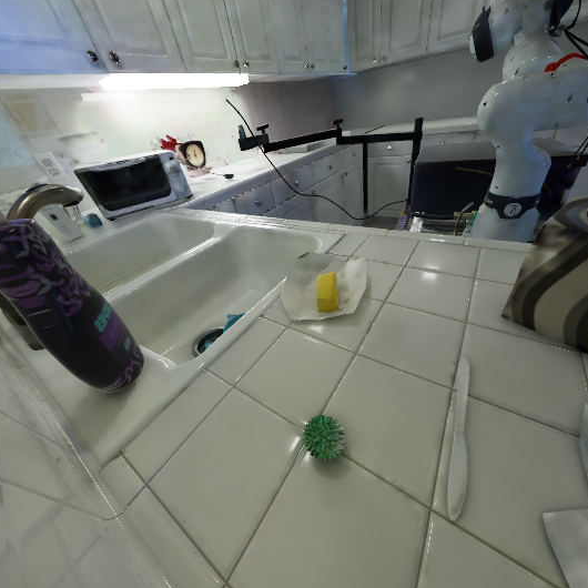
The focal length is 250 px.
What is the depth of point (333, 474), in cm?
21.5
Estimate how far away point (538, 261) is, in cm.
26.8
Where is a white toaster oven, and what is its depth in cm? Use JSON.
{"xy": [155, 169], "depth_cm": 101.9}
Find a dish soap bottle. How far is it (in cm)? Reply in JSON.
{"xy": [95, 346], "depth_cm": 27.1}
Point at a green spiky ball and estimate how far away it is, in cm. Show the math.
Location: (321, 442)
Edge pixels: (302, 437), (340, 437)
Span in pixels = 340 − 302 = 38 px
Actual span ≈ 3.4 cm
Depth = focal length × actual span / span in pixels = 250 × 3.4 / 38 = 22.4 cm
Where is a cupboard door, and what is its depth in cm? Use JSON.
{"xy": [259, 57], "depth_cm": 155.7}
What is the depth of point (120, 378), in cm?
30.2
